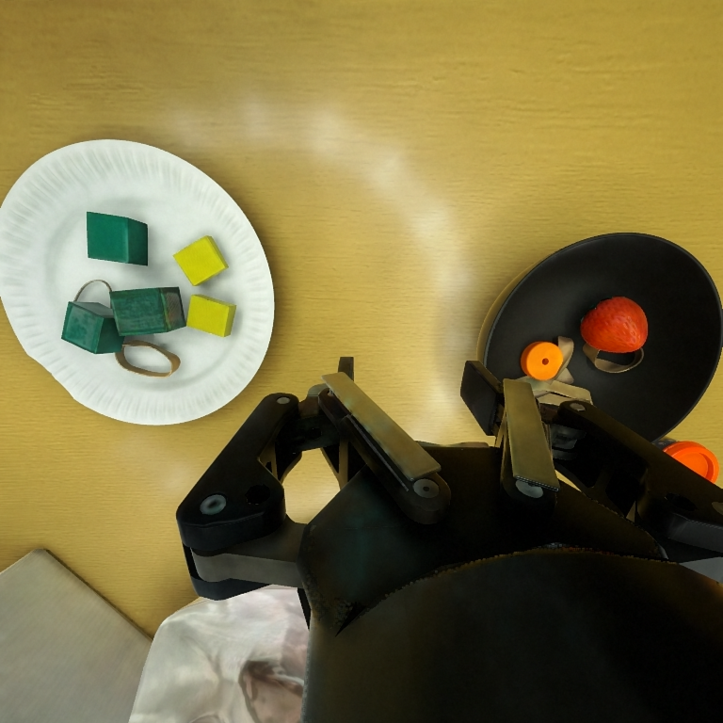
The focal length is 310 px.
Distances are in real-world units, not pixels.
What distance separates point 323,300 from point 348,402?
0.191 m

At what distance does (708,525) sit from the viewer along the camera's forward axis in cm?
7.2

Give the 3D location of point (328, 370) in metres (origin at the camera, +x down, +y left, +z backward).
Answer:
(0.008, 0.031, -0.290)

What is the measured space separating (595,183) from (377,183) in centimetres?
18.2

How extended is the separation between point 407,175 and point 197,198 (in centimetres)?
16.9

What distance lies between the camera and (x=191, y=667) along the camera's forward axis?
0.289 metres

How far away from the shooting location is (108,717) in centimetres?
29.1

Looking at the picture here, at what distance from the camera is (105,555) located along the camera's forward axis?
332 mm

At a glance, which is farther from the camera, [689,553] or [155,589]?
[155,589]

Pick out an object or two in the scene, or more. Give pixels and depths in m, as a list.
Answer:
- green block (95, 335): 0.244 m
- yellow block (203, 251): 0.250 m
- red strawberry toy (627, 324): 0.236 m
- orange disc (537, 367): 0.275 m

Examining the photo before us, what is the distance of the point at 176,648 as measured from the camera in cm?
29.0

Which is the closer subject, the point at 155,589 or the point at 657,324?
the point at 657,324

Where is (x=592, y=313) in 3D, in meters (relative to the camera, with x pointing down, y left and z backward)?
(-0.040, -0.191, -0.254)

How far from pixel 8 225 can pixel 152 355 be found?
0.137 metres

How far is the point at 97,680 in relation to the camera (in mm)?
299

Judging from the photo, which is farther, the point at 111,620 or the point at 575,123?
the point at 111,620

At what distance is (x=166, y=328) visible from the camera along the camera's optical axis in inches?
9.66

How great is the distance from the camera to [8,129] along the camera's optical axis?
0.241 metres
